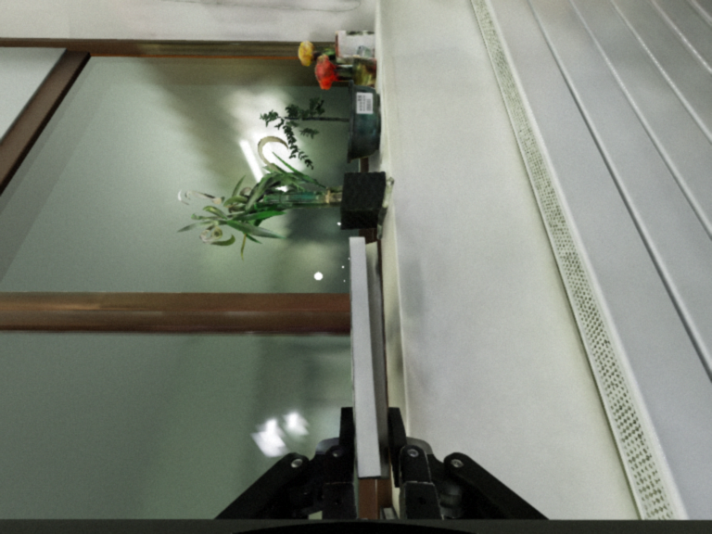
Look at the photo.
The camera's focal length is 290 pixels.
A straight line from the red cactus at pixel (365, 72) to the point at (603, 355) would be 644 mm long.
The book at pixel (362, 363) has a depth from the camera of 146 mm.
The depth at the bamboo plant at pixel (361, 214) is 434 mm.
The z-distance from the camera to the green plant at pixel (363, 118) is 483 mm.
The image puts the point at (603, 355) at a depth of 267 mm.
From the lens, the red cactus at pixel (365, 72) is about 615 mm away.
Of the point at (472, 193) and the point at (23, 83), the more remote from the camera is the point at (23, 83).
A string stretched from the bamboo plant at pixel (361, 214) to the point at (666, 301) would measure 345 mm.
